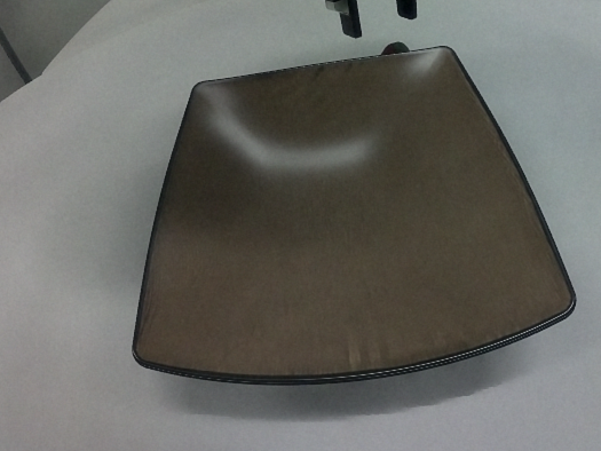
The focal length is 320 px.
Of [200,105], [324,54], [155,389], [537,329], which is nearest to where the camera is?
[537,329]

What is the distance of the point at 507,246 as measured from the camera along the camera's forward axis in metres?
0.136

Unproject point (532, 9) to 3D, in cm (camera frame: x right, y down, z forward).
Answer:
(34.9, -32.6, 32.3)

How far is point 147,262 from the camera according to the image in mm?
167

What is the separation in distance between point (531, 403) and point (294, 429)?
0.449 ft

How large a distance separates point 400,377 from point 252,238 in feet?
0.387

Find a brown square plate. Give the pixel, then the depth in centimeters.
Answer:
[260,240], 19.4 centimeters

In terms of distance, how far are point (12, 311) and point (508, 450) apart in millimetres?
438

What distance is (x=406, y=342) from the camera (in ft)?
0.417

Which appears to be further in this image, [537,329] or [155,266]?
[155,266]

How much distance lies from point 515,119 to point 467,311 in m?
0.204

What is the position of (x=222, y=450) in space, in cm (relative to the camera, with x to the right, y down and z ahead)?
(-5.2, 13.7, 16.4)

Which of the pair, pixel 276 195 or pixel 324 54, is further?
pixel 324 54

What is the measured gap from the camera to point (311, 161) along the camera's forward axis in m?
0.221

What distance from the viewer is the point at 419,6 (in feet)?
1.179

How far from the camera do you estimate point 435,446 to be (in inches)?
5.54

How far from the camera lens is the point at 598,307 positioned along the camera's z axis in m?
0.145

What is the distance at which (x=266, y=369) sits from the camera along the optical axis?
131mm
